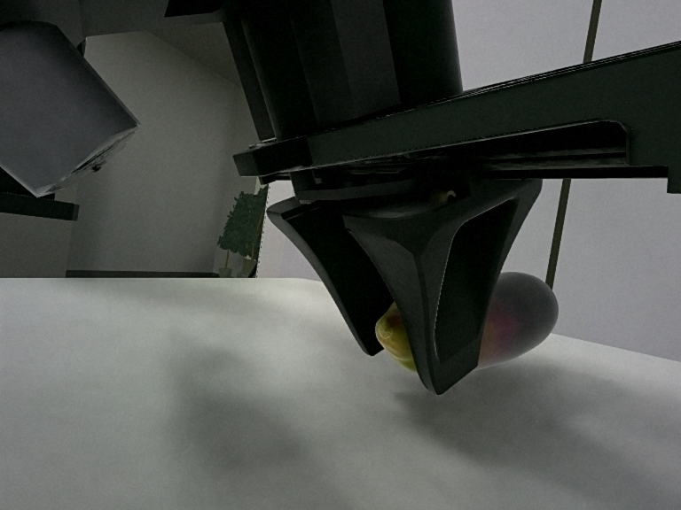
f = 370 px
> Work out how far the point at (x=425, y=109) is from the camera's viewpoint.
~6.9 cm
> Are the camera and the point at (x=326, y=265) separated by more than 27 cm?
no
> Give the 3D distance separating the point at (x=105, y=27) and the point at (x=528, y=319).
~19.5 cm
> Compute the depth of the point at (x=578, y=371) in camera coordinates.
~24.5 cm
